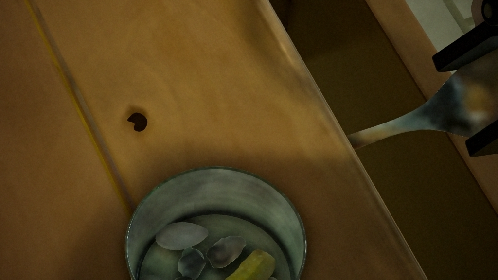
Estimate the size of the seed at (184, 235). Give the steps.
Physical span ≈ 1.9 cm
Edge pixels: (155, 238), (208, 233)
Span in pixels = √((208 - 155)² + (238 - 233)²) = 53 px
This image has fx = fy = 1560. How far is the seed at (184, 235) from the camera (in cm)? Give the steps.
Depth = focal length · physical span / span in pixels = 1560 · 1.9 / 53 = 55.9 cm
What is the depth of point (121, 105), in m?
0.592
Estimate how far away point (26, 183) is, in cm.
57.3
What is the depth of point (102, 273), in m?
0.555
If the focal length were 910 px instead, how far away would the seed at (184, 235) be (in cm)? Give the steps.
Depth = focal length · physical span / span in pixels = 910 · 1.9 / 53 = 32.6 cm
